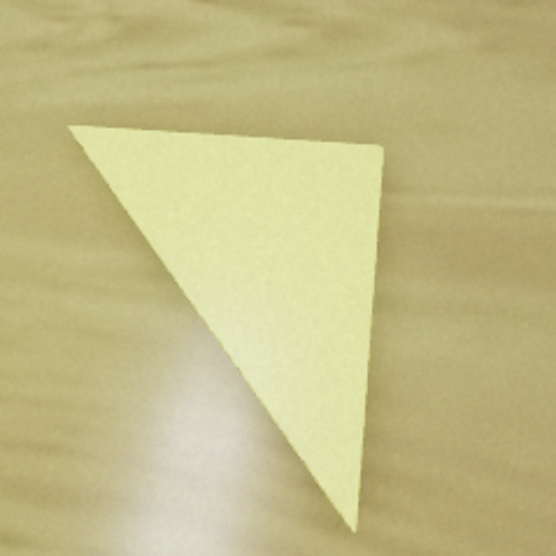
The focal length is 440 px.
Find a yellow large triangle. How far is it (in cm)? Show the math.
Position in the image: (310, 252)
Edges: (210, 330), (378, 211)
Apparent size = sqrt((378 - 210)^2 + (330 - 211)^2) = 206 px
True size: about 4.6 cm
Distance from the camera = focal length * true size / apparent size = 440 * 4.6 / 206 = 9.8 cm
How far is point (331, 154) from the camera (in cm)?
10.7
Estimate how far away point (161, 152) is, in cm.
11.4
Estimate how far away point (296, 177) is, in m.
0.106
